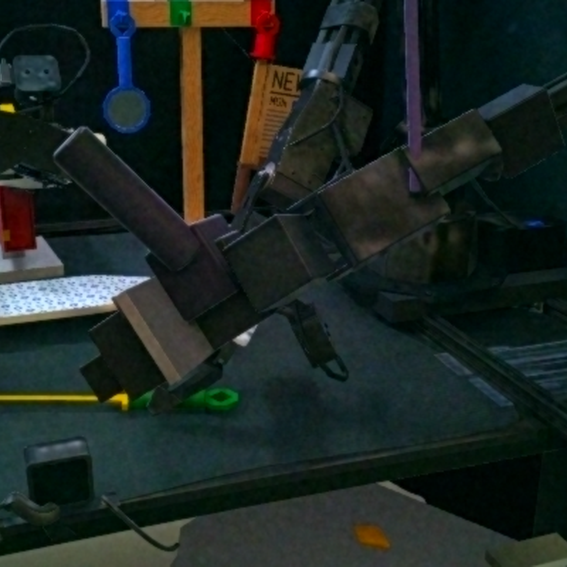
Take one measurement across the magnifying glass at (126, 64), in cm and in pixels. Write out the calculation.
Real span ≈ 15.5 cm
Opposite edges: (126, 13), (126, 132)
Span in the image = 132 − 13 = 119 px
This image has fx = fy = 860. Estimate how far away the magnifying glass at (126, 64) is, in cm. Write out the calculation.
Distance from the camera = focal length × real span ÷ span in the image = 860 × 15.5 ÷ 119 = 112.0 cm
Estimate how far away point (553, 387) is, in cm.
84.4
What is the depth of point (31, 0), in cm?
122.6
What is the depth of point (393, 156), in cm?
43.5
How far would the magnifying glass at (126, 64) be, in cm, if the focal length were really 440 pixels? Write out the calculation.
Distance from the camera = focal length × real span ÷ span in the image = 440 × 15.5 ÷ 119 = 57.3 cm
